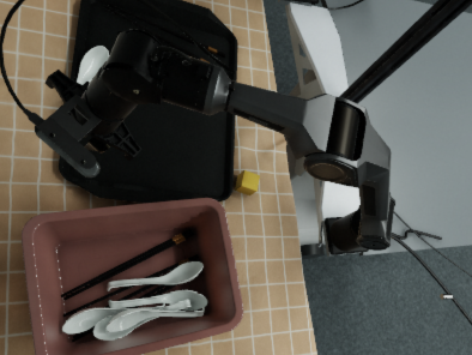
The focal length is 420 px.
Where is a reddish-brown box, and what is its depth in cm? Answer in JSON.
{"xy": [78, 241], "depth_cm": 70.1}
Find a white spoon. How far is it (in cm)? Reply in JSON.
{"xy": [182, 276], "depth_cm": 74.8}
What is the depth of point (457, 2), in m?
0.66
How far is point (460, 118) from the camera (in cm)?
114.8
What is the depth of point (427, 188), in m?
1.04
